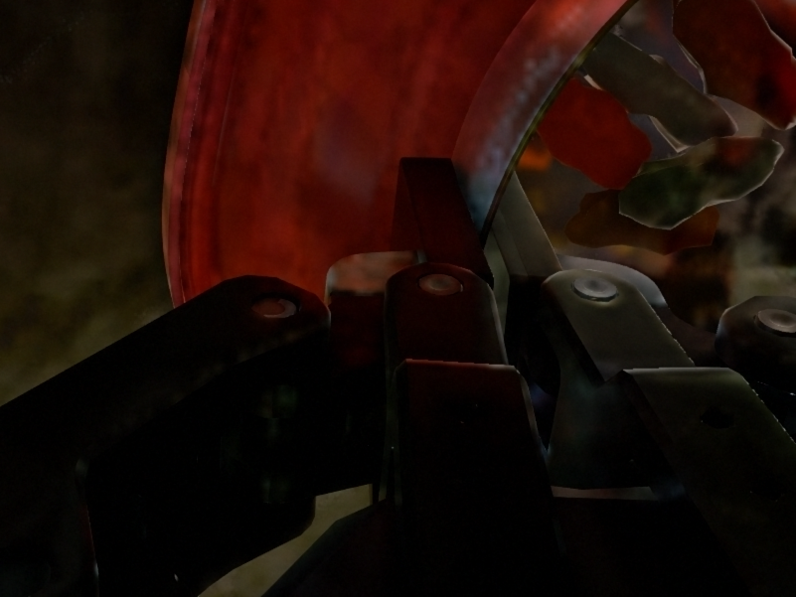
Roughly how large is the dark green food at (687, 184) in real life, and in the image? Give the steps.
Actual size ≈ 3.1 cm
Edge pixels: (619, 209), (783, 150)
Apparent size = √((783 - 619)² + (209 - 150)²) = 174 px
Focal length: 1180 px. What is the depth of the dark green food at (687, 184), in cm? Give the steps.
Distance from the camera = focal length × actual size / apparent size = 1180 × 3.1 / 174 = 21.0 cm
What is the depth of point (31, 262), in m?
0.229
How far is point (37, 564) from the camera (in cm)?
8.8
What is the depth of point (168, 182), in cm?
21.8
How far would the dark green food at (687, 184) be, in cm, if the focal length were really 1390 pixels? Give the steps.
Distance from the camera = focal length × actual size / apparent size = 1390 × 3.1 / 174 = 24.8 cm
